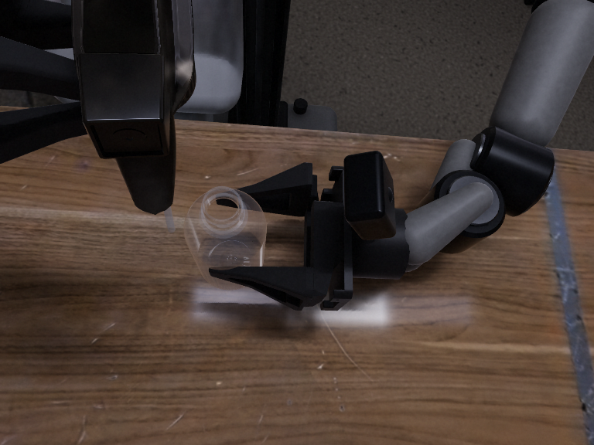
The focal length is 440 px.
Input: what depth is the clear dispenser bottle at x=226, y=231 at
Output: Approximately 0.287 m.
Input: what depth is the black spray nozzle at x=136, y=131 at
Output: Approximately 0.085 m.
Input: what depth is the surface at x=364, y=7 at
Output: Approximately 1.703 m.
Input: what depth is the surface at x=436, y=204 at
Output: Approximately 0.327 m.
Input: what depth is the surface at x=515, y=390 at
Output: Approximately 0.394 m.
Input: what depth is the surface at x=384, y=80 at
Output: Approximately 1.589 m.
Input: depth from camera for the surface at x=413, y=351
Output: Approximately 0.397 m.
